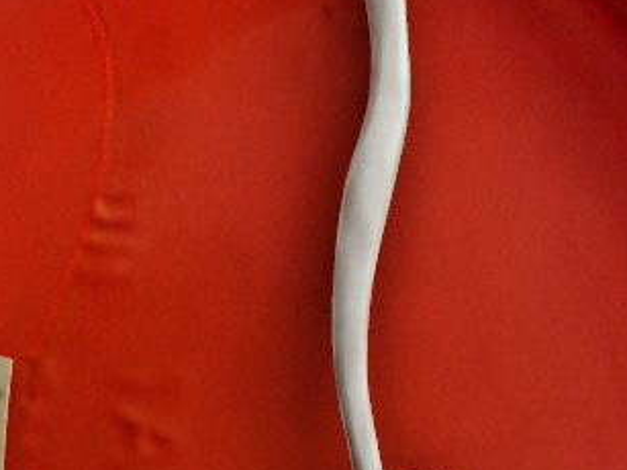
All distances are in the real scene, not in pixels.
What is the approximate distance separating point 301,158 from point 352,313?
0.038m

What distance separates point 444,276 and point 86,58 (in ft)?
0.317

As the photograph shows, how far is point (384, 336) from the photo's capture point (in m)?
0.108

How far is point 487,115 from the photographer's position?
0.123m

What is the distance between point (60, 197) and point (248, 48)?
0.052 meters

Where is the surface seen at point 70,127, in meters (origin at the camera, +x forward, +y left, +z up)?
(0.130, 0.055, 0.024)

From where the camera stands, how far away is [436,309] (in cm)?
10.9

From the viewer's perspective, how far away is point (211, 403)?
0.348 feet

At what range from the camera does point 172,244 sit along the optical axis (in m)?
0.118

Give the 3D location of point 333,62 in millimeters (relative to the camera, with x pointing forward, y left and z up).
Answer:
(131, -4, 37)

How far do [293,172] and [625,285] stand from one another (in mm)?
69

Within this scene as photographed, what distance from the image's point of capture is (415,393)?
0.340 ft

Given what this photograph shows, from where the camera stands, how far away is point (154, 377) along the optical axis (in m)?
0.109

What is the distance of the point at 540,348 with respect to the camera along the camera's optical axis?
0.104 m

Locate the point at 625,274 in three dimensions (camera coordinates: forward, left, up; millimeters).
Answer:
(108, -60, -8)

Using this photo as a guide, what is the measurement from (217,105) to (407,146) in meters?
0.041

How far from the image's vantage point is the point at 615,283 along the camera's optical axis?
0.107 m
